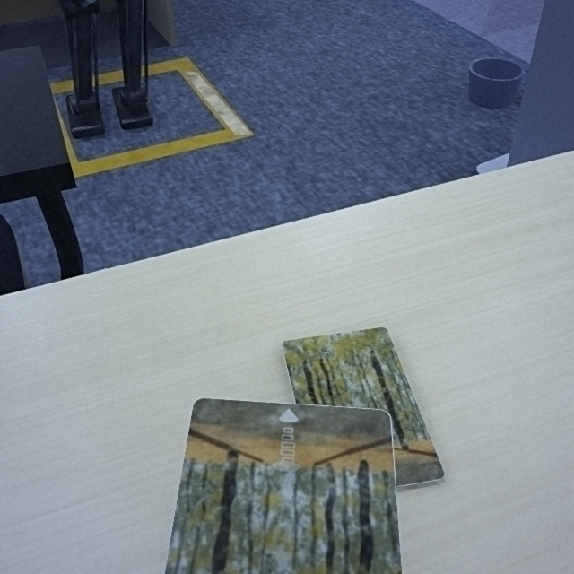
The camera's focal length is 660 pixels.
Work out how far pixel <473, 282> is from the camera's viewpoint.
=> About 14.1 in.
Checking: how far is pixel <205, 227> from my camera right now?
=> About 63.9 in.
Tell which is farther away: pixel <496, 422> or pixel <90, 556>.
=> Pixel <496, 422>.
